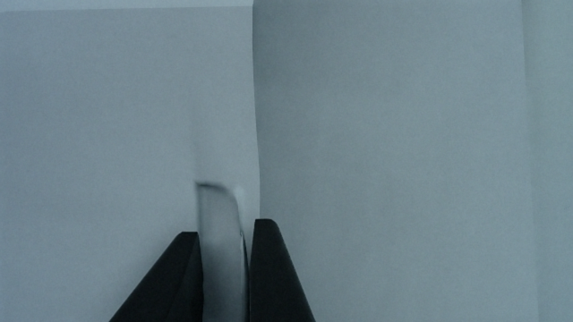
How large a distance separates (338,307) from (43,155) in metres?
0.095

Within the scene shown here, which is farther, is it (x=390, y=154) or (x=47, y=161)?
(x=390, y=154)

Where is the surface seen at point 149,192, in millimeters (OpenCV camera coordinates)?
(-23, 5, 117)

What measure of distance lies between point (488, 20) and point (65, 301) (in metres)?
0.131

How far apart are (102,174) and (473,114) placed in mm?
107

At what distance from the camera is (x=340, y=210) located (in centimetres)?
18.9

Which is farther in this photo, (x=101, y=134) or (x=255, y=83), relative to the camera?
(x=255, y=83)

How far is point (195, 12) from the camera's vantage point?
0.109 m

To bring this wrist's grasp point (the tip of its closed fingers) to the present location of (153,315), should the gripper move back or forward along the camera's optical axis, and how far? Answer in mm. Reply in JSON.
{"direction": "back", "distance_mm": 30}

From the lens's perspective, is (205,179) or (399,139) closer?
(205,179)

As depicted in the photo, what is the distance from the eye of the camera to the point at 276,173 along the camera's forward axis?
7.60 inches

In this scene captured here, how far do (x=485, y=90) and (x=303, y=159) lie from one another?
5.3 cm

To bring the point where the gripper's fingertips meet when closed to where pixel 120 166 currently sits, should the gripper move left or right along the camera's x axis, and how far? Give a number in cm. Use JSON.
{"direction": "left", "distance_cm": 1.9}

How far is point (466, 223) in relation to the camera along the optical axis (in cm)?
18.3

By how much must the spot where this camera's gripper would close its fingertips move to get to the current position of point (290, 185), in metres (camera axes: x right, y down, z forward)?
(0.011, -0.008, 0.077)

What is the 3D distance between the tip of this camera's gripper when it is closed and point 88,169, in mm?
29

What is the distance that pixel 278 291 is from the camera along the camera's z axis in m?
0.085

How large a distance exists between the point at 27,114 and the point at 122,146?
20 mm

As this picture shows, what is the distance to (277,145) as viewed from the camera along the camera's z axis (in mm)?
194

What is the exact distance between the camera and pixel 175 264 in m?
0.099

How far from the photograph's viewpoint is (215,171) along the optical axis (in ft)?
0.365

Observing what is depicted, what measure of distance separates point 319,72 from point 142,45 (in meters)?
0.088

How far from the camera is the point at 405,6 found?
0.192 m

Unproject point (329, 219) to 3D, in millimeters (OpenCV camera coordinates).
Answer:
(12, 16, 189)

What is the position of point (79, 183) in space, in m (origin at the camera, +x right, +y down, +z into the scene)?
(-0.037, 0.004, 0.121)
